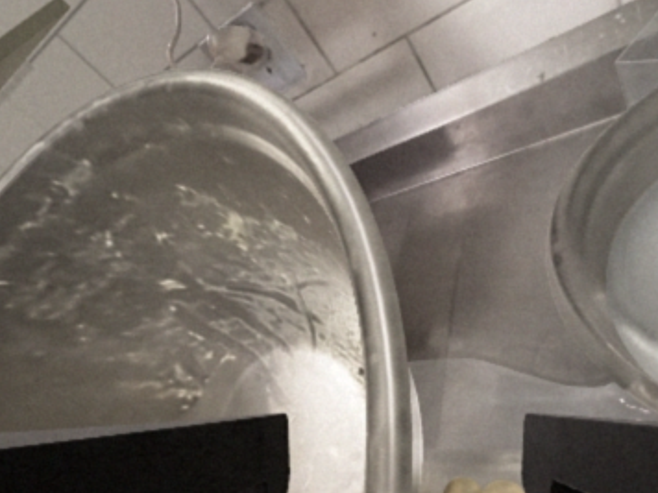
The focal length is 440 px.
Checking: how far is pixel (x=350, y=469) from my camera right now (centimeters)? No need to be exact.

21cm.

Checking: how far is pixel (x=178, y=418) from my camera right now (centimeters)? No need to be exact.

27cm.

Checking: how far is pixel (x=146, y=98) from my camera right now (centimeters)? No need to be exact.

18cm.

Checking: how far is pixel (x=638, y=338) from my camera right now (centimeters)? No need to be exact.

21cm.

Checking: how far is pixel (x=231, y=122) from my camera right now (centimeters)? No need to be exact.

16cm.

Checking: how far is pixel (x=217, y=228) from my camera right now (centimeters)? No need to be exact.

23cm.

